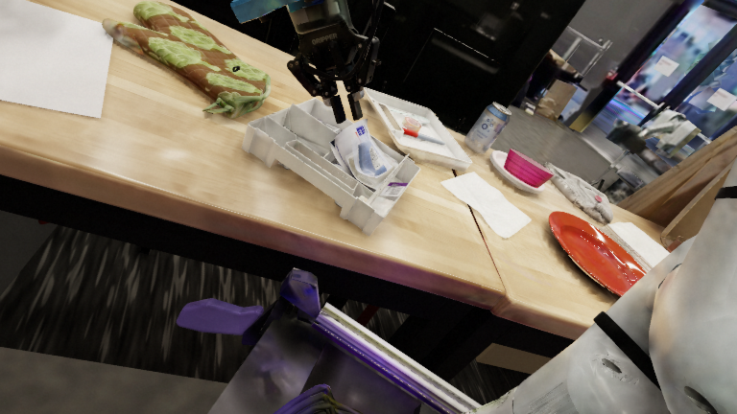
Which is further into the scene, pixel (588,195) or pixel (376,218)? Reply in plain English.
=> Between pixel (588,195) and pixel (376,218), the greater distance from the camera belongs to pixel (588,195).
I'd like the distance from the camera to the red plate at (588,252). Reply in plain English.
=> The red plate at (588,252) has a depth from the camera of 86.4 cm.
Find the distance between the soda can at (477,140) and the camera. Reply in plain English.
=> The soda can at (477,140) appears at a camera distance of 100.0 cm.
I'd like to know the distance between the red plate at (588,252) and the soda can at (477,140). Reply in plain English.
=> The segment joining the red plate at (588,252) and the soda can at (477,140) has a length of 35.9 cm.
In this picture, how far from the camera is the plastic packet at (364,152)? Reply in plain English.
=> The estimated depth of the plastic packet at (364,152) from the camera is 58.3 cm.
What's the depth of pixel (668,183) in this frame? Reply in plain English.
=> The estimated depth of pixel (668,183) from the camera is 128.6 cm.
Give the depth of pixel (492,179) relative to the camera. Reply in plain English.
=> The estimated depth of pixel (492,179) from the camera is 94.0 cm.
